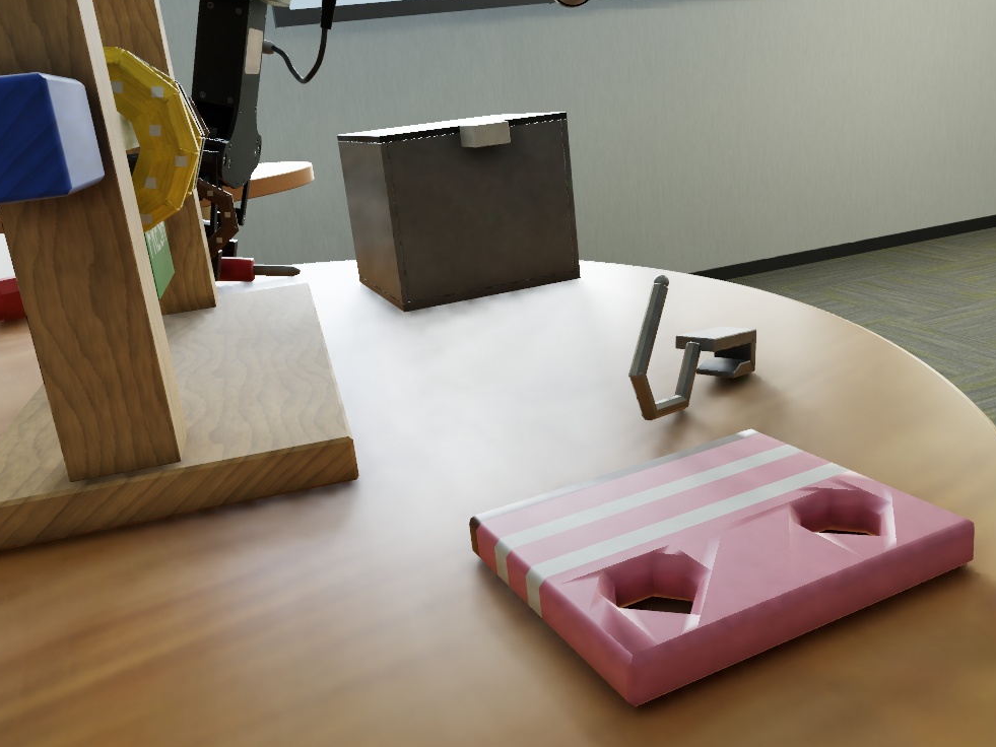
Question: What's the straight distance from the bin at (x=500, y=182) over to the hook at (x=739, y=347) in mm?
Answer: 169 millimeters

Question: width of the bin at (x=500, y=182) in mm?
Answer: 79 millimeters

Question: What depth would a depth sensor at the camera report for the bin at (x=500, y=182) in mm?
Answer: 409 millimeters

